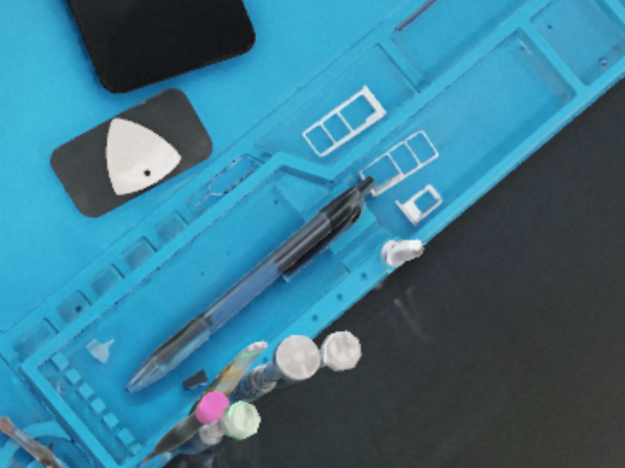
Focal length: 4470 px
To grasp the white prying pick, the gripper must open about 0.03m.
